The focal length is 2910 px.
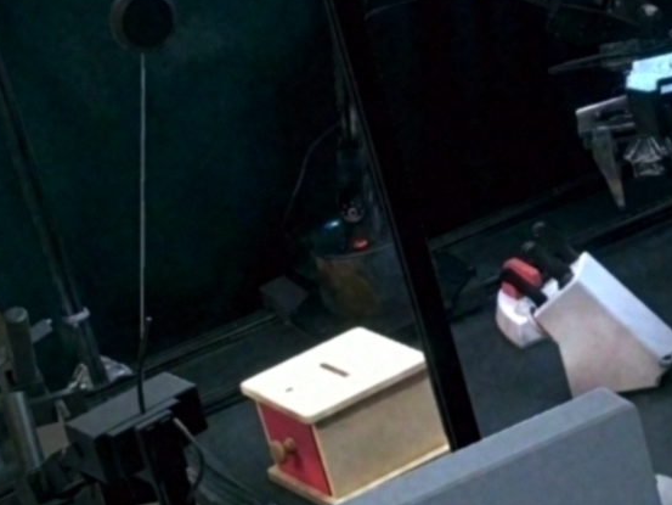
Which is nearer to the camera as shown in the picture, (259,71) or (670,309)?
(670,309)

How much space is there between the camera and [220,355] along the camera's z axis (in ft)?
11.11

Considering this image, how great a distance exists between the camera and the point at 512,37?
3466 mm

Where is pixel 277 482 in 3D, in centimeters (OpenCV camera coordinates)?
(-6.0, 23.7, 300.1)

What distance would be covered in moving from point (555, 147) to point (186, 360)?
52.8 cm

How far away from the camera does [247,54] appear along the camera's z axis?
136.01 inches

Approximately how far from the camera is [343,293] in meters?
3.27

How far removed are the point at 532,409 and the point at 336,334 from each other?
328mm

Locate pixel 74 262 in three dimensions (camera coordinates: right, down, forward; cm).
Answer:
(-29.9, 1.1, 333.9)

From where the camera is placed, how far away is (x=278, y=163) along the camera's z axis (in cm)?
344.1

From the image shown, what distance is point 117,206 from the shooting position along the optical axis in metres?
3.33

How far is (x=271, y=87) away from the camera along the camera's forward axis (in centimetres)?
344.9

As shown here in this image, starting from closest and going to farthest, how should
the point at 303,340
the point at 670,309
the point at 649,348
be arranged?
the point at 649,348 < the point at 670,309 < the point at 303,340

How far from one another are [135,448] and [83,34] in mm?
1137

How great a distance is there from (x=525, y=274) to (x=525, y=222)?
36.0 cm

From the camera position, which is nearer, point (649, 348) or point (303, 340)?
point (649, 348)

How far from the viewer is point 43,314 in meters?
3.35
